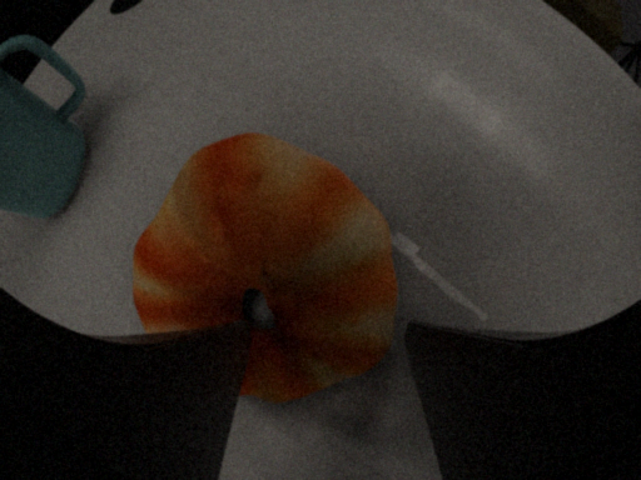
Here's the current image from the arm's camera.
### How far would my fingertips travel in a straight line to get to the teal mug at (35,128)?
18.3 centimeters

